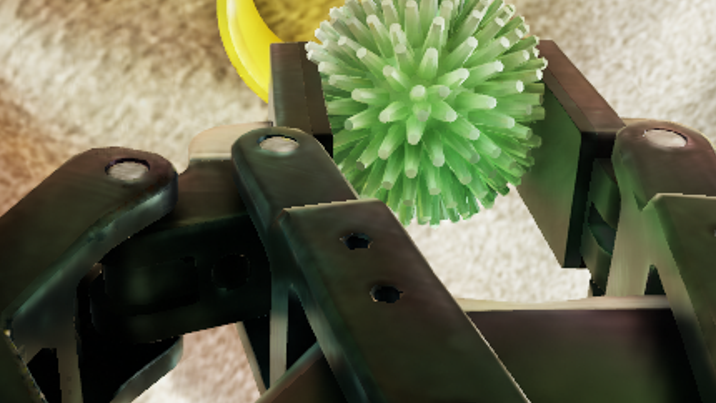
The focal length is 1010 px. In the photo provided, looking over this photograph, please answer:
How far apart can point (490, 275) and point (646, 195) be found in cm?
17.7

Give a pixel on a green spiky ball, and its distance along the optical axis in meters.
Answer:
(388, 59), 0.149 meters

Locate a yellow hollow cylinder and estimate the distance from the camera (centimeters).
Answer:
(242, 34), 24.0 centimeters

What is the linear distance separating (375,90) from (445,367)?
7.1 cm

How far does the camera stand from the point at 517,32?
14.7 cm

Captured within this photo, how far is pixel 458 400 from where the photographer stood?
7.8 cm

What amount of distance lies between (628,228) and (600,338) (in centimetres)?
2.5

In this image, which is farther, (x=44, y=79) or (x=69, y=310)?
(x=44, y=79)

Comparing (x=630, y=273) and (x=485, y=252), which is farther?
(x=485, y=252)

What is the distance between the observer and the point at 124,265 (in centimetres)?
11.5

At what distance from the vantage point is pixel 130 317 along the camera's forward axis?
119 mm

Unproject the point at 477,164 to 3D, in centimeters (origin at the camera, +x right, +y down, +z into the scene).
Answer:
(1.7, -0.5, 14.8)

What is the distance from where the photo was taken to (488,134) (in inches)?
5.99

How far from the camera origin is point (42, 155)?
25.8 cm

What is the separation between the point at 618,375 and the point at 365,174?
0.068 meters

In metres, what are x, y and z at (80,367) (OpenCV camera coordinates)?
(-0.033, 0.020, 0.119)

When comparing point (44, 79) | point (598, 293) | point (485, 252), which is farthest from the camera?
point (485, 252)

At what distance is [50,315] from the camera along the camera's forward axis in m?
0.098

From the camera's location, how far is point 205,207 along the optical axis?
12.0cm
